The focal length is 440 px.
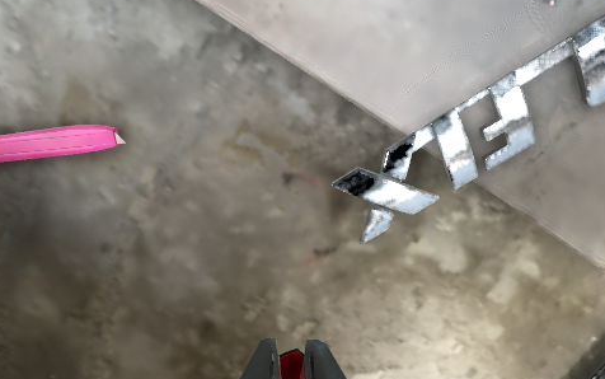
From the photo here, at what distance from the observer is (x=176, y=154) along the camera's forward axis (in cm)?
24.8

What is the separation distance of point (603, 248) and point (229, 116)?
0.693 ft

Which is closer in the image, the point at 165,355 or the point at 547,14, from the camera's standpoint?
the point at 547,14

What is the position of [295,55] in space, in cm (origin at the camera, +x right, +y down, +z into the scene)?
(-0.3, -6.1, 19.7)

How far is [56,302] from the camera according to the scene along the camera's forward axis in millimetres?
275

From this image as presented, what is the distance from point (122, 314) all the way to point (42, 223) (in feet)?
0.244

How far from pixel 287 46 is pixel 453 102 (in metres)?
0.081

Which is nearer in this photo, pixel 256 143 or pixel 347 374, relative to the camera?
pixel 256 143

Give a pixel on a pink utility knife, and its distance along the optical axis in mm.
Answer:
(14, 146), 239 mm

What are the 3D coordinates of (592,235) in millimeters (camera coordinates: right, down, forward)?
(151, 24, 229)

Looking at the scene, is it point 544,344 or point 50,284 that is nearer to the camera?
point 50,284

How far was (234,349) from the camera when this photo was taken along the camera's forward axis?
28.8 cm

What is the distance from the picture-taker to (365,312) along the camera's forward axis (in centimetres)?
28.2

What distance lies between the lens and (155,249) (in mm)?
265

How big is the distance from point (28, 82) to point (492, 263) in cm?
28.8

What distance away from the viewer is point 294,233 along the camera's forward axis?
0.264 meters

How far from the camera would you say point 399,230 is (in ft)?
0.869

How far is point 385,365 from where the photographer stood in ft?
0.966
